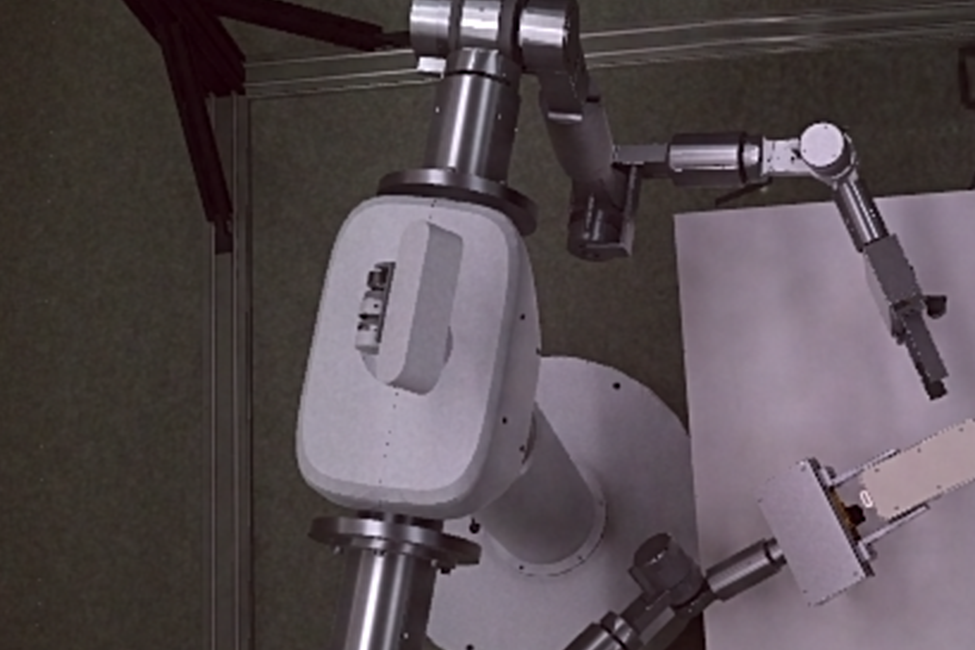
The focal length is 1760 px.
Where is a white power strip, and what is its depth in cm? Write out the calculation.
Location: (957, 465)
Endpoints: (918, 443), (943, 495)
Apparent size = √((943 - 918)² + (495 - 443)²) = 58 px
Actual size ≈ 7.1 cm
Distance = focal length × actual size / apparent size = 1760 × 7.1 / 58 = 215.4 cm
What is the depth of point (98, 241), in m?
3.177
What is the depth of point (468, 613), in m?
2.692
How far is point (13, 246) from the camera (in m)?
3.180
